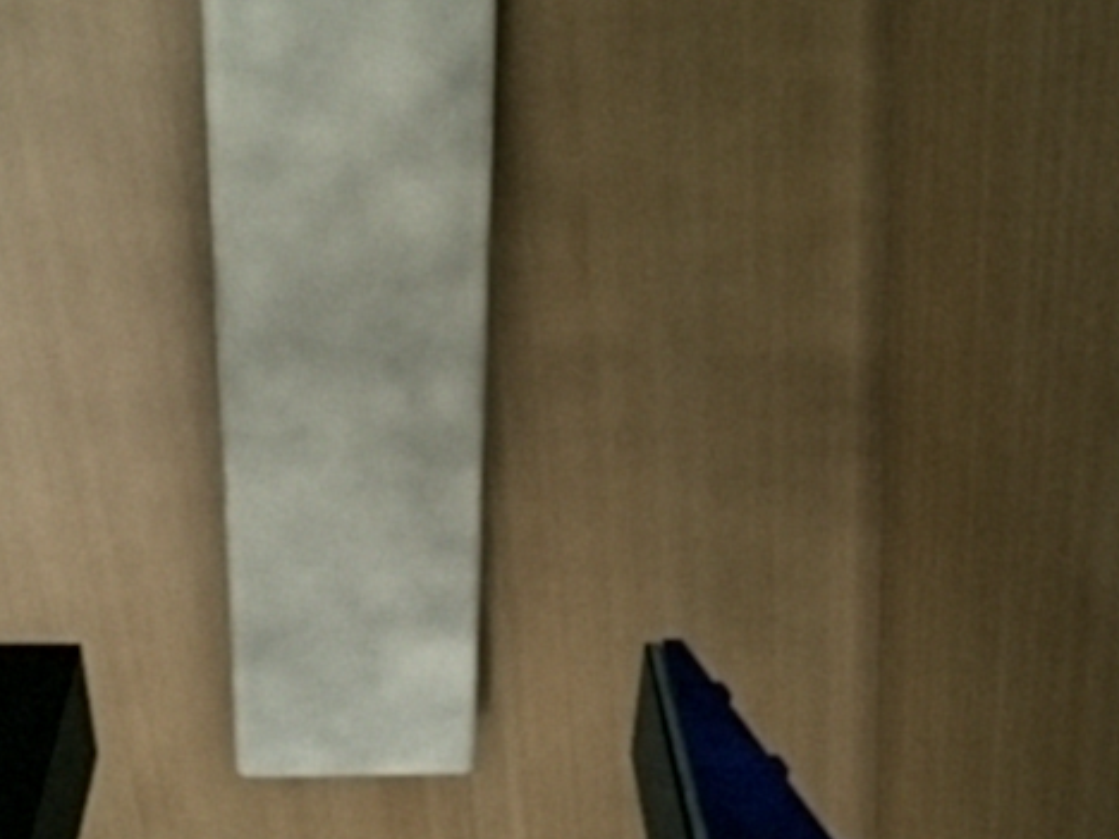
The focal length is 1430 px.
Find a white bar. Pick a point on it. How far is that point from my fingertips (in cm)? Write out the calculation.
Where the fingertips would meet: at (364, 684), depth ≈ 12.0 cm
White bar: at (376, 656), depth ≈ 17.3 cm
Ahead = object depth − fingertip depth = 17.3 − 12.0 = 5.3 cm
Right of the fingertips ≈ 0.1 cm
Down from the fingertips ≈ 0.7 cm
Distance = √(ahead² + right² + down²) = √(5.3² + 0.1² + 0.7²) = 5.3 cm
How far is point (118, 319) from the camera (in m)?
0.168
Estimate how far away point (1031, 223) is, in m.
0.130
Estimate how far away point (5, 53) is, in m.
0.157
